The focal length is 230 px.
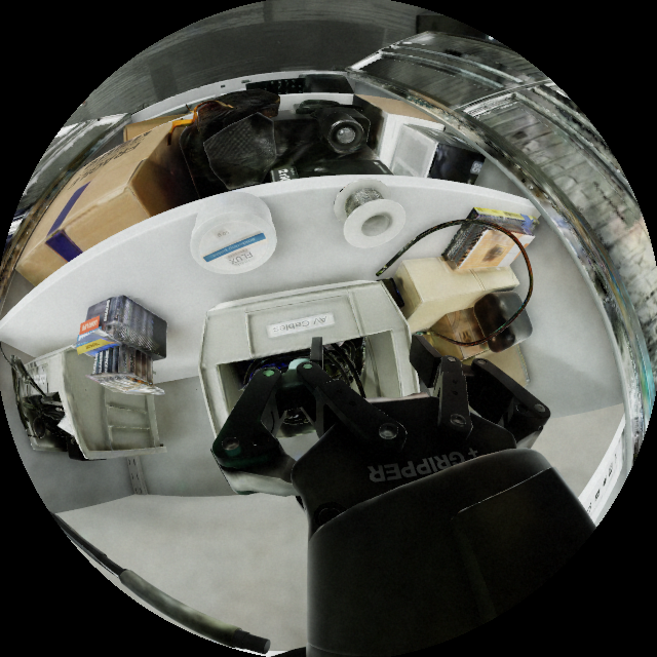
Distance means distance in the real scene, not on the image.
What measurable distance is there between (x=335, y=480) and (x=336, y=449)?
0.041ft

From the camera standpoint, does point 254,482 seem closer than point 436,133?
Yes

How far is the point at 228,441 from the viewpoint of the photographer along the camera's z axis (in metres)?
0.064

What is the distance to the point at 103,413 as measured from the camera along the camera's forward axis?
0.712 feet

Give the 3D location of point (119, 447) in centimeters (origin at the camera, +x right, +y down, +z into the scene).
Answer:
(-34.2, 19.4, 22.9)

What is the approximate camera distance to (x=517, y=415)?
6.7 cm

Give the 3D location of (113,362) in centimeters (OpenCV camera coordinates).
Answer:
(-22.2, 3.5, 16.2)

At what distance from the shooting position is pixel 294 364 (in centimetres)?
12.1

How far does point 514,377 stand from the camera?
294 mm

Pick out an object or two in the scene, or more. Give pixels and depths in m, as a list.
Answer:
- solder wire spool [370, 199]: 0.150 m
- battery pack [128, 324]: 0.176 m
- white carton [389, 119]: 0.269 m
- black equipment [333, 130]: 0.281 m
- black bag [224, 141]: 0.222 m
- dark cord [474, 221]: 0.183 m

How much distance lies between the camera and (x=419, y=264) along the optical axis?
27.0 centimetres

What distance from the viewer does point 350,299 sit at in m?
0.225

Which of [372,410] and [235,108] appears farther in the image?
[235,108]

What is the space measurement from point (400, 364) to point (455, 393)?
0.146 m

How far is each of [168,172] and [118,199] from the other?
13.3 centimetres

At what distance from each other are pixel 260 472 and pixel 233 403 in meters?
0.180

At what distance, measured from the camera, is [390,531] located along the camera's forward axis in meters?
0.027

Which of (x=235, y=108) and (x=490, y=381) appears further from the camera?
(x=235, y=108)
